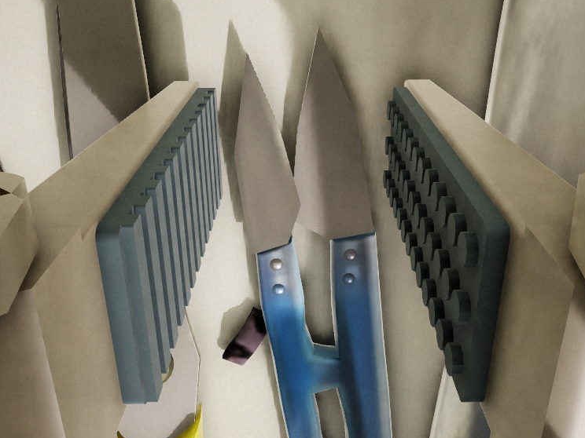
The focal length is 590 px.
Distance of the blue thread snips at (297, 360) from the lens, in centimetres?
12.1 cm
Report the point-to-point distance between the dark purple-brown scrap at (252, 326) and the blue thread snips at (297, 360). Report lengths in centimetres.
1.2 cm
Work out how far the dark purple-brown scrap at (252, 326) is from the camera's viewpoint. Report lengths in centimetres.
12.1 cm
Can you estimate how far the spot at pixel (139, 97) is from the spot at pixel (362, 47), in centimetres?
4.0 cm
